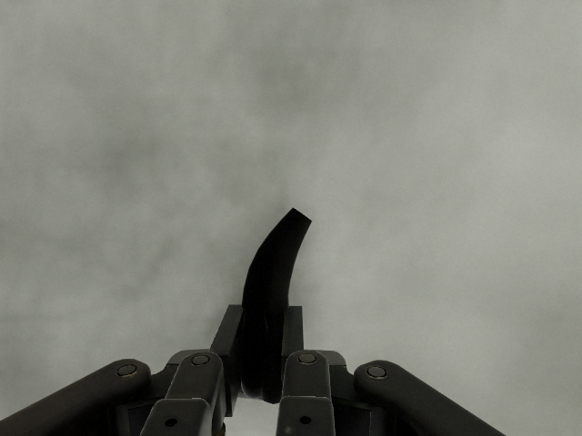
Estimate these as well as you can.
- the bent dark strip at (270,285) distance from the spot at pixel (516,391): 14 cm
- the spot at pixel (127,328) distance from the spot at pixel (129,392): 11 cm
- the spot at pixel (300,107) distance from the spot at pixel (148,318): 12 cm
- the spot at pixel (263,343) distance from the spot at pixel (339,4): 13 cm
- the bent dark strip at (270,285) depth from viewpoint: 15 cm
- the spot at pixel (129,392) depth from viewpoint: 10 cm
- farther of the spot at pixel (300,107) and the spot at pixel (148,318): the spot at pixel (148,318)
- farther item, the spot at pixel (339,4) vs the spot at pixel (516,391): the spot at pixel (516,391)
